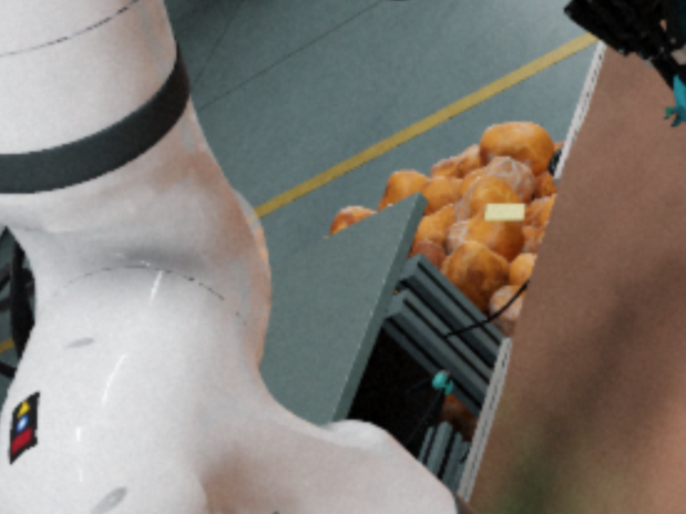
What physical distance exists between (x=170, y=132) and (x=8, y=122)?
7.1cm

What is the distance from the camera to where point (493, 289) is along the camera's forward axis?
7.495 feet

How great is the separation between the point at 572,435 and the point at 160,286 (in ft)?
1.590

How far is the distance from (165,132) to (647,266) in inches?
24.69

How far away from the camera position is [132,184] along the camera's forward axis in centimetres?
74.6

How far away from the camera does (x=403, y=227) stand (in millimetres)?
2178

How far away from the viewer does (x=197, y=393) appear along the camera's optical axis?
0.767m

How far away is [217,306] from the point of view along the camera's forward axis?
81.9 centimetres

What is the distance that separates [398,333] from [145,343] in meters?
1.337

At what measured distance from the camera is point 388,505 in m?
0.855

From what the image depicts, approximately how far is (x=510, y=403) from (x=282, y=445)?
0.520 metres

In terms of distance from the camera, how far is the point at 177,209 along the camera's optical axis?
80.9cm

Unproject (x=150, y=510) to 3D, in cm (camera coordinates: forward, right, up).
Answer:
(73.8, -8.0, -10.6)

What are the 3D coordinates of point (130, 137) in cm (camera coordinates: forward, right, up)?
(73.4, -8.9, 5.0)

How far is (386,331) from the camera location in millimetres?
2103

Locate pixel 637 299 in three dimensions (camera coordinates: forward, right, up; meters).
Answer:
(1.273, 0.216, -0.031)

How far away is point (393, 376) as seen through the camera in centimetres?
218.0
